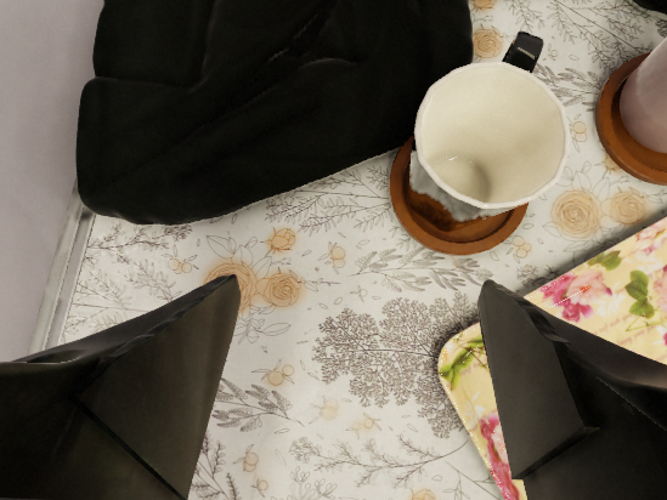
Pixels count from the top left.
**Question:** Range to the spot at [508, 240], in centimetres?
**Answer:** 34.0 centimetres

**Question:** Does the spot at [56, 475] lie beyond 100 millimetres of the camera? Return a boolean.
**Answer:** false

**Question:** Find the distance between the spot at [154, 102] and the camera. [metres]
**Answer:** 0.326 metres

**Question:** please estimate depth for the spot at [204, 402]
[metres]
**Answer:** 0.128 metres

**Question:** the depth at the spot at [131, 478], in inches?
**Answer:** 3.7 inches

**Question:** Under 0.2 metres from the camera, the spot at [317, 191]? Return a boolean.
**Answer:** false

